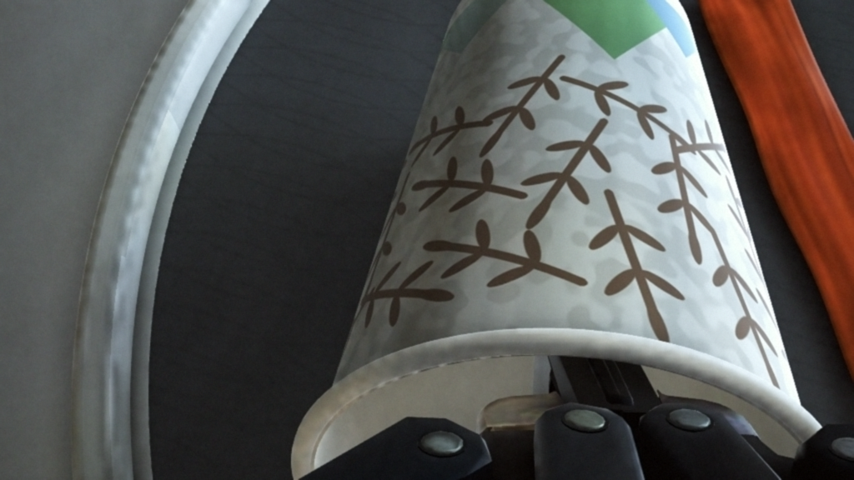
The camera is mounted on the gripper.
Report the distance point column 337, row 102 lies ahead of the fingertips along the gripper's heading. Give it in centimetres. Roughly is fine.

Only counting the approach direction, point column 337, row 102 is forward of the fingertip plane by 12cm.

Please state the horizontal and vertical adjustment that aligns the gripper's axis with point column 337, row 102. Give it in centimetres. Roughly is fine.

In the plane at right angles to the fingers, the tool must move to align with point column 337, row 102 by 4cm left and 2cm up.

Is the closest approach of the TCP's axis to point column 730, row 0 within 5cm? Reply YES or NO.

NO

